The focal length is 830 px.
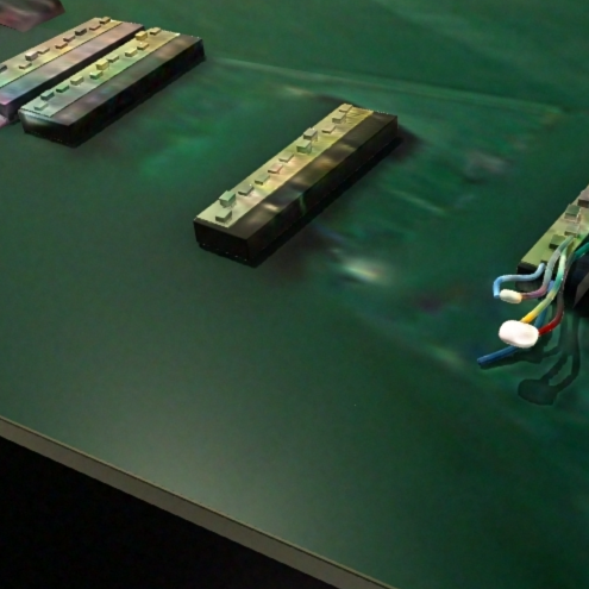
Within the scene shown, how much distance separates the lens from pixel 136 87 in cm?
98.5

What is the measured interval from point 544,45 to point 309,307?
557mm

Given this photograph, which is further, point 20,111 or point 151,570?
point 151,570

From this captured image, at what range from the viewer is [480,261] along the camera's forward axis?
72.3cm

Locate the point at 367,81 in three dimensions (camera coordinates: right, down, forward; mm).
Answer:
(87, -255, 995)

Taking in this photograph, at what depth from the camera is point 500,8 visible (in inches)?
44.59

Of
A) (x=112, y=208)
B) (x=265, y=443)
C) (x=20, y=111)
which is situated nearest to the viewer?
(x=265, y=443)

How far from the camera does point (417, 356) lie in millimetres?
641

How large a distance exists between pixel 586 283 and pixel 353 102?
390mm

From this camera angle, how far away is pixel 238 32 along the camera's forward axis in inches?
44.57

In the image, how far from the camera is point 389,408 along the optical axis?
60.2 cm

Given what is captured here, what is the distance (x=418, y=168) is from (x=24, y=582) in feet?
3.16

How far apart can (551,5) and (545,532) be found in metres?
0.84

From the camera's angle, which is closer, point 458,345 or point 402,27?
point 458,345

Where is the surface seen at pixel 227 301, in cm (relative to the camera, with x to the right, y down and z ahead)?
(-5.6, 0.6, 70.3)

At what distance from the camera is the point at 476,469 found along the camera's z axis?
55.8 cm

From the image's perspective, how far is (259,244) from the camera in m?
0.75
